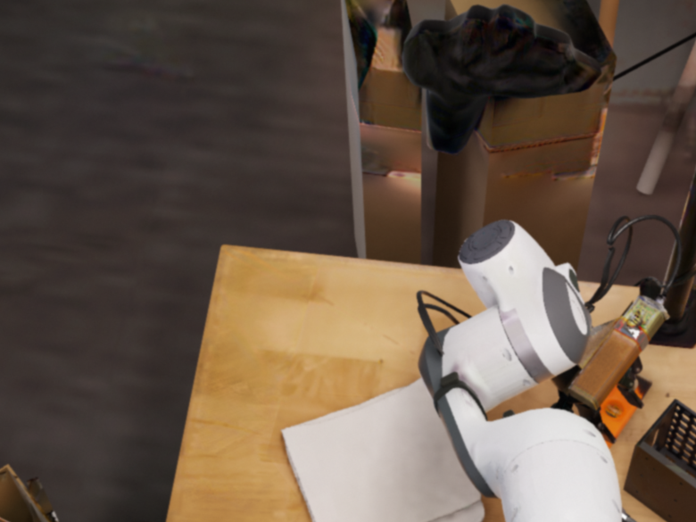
The white cloth seen at <348, 476> sits 2.15 metres from the camera.
Pixel <255, 263> sits 2.32 metres from the camera.
Pixel <355, 487> sits 2.14 metres from the camera.
Pixel <256, 351> sits 2.25 metres from the camera.
Pixel <495, 388> sits 1.84 metres from the camera.
Pixel <428, 360> sits 1.85 metres from the camera.
Looking through the camera, pixel <195, 493> is about 2.16 metres away.
Pixel <642, 503> sits 2.13 metres from the camera.
